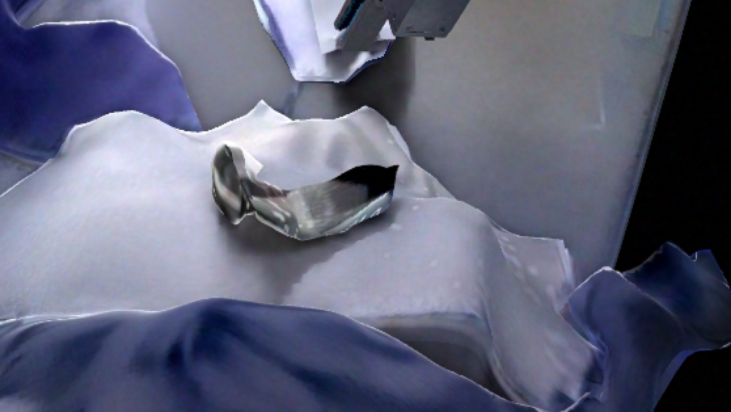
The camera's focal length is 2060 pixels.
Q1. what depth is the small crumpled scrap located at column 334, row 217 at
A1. about 1.47 m

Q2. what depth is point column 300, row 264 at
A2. about 1.46 m

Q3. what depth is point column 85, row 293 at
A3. about 1.47 m

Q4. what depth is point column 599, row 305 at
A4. about 1.49 m

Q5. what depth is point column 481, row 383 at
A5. about 1.46 m

